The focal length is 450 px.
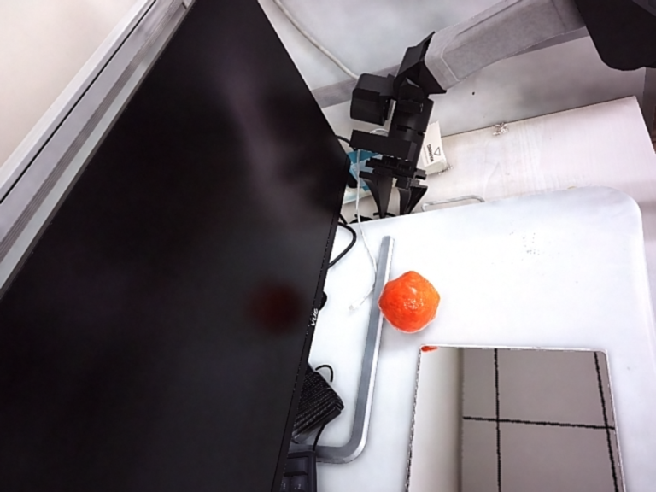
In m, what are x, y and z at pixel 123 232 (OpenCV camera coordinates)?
(-0.147, -0.009, 0.321)

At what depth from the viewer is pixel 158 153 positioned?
0.357 metres

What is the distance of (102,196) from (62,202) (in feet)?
0.093

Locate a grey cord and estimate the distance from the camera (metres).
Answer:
[348,72], 0.751 metres

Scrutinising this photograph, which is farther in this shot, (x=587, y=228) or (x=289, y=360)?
(x=587, y=228)

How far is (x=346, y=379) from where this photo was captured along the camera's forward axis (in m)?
0.580

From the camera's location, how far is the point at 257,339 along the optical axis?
445 mm

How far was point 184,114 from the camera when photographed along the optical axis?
387mm

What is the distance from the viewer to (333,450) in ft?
1.715

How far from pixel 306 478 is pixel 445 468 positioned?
0.155m

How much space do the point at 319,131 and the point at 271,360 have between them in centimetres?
31.9

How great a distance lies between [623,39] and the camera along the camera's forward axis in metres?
0.463

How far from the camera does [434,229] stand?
66.3cm

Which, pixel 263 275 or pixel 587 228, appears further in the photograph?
pixel 587 228

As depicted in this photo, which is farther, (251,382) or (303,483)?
(303,483)

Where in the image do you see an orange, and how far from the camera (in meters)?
(413, 312), 0.526 meters

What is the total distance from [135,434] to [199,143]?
0.791 ft

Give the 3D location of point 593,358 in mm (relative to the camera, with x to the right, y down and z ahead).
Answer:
(277, 117, 467)

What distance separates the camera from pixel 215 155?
1.372 ft
